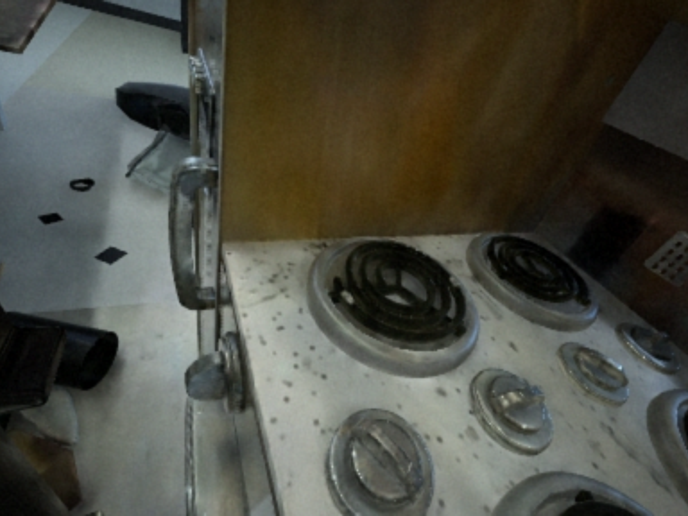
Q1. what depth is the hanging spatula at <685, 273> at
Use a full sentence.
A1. The hanging spatula at <685, 273> lies at roughly 248 millimeters from the camera.

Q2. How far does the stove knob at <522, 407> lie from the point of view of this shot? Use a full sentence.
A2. The z-distance from the camera to the stove knob at <522, 407> is 191 millimeters.

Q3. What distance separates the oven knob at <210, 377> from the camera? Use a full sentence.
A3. The distance between the lens and the oven knob at <210, 377> is 222 millimeters.

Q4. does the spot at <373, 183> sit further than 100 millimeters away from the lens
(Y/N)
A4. Y

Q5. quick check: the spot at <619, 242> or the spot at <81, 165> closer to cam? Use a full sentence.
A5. Of the two, the spot at <619, 242> and the spot at <81, 165>, the one nearest the camera is the spot at <619, 242>.

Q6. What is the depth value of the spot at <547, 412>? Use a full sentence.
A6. The distance from the camera to the spot at <547, 412> is 200 millimeters.

